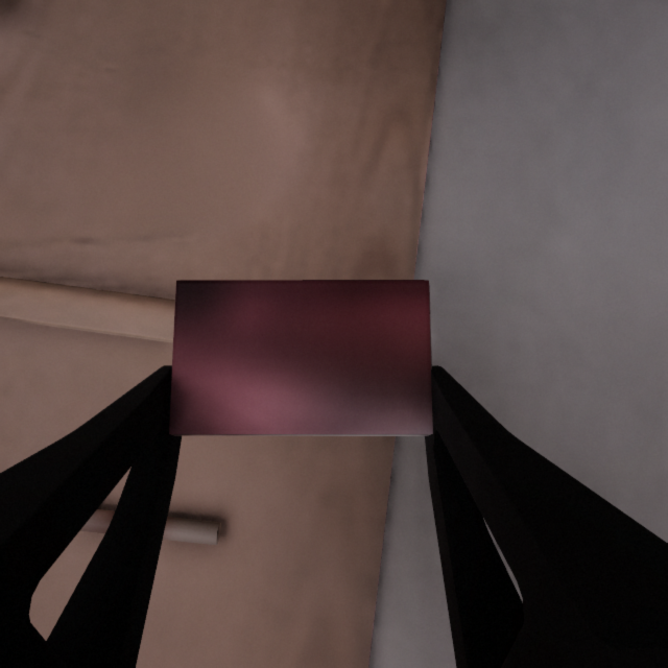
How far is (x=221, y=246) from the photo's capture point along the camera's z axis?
260 mm

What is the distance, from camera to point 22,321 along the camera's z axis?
25.1 cm

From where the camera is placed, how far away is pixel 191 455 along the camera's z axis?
0.803 feet

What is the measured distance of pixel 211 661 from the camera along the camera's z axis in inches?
9.11

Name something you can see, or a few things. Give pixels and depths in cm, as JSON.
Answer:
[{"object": "eraser", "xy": [339, 363], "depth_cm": 11.4}, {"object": "wooden stick", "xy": [208, 531], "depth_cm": 23.0}]

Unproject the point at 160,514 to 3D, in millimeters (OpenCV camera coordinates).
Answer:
(-37, 38, 109)

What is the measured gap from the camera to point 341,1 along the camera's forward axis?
0.28 meters

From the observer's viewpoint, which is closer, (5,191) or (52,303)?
(52,303)

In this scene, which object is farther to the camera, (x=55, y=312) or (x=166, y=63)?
(x=166, y=63)

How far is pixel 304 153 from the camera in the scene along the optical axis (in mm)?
267

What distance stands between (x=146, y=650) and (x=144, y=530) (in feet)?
0.56

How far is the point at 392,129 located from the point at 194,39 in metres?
0.12

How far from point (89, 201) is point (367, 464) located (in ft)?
0.63

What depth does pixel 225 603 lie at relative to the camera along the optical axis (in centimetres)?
23.5

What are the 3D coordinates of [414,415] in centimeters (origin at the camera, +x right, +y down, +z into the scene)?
(1.8, 1.8, 11.3)

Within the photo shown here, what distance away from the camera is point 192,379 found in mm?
114

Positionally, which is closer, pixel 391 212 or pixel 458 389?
pixel 458 389

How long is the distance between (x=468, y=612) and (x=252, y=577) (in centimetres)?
16.5
